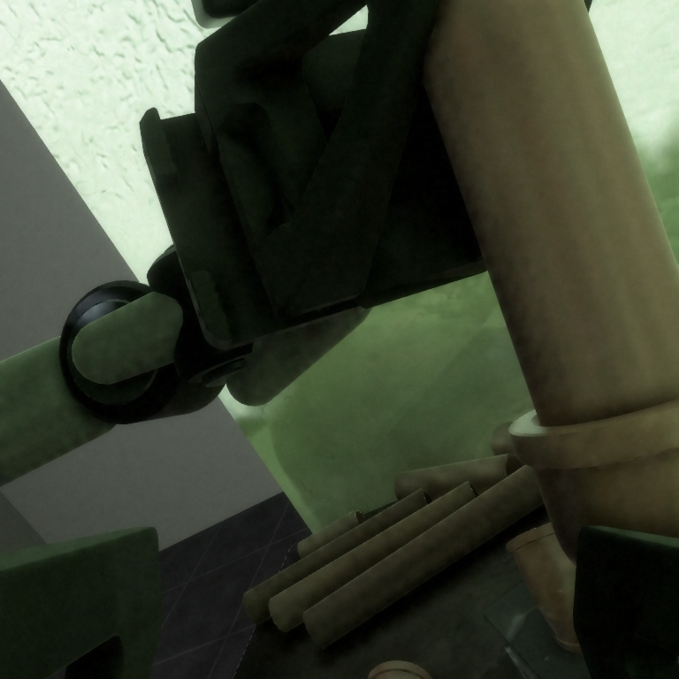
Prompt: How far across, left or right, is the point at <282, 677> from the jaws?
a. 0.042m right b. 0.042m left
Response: b

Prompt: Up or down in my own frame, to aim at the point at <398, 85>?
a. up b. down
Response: a

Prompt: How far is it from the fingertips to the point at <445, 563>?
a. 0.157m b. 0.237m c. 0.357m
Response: c

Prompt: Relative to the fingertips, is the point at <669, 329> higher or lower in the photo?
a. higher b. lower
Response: a

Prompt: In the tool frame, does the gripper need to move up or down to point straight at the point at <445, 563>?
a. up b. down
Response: b

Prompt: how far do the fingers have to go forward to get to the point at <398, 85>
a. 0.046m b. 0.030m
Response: b

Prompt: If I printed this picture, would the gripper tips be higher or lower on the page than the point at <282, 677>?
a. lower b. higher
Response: b

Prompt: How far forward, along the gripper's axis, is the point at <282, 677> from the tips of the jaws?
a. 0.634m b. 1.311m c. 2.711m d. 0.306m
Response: d

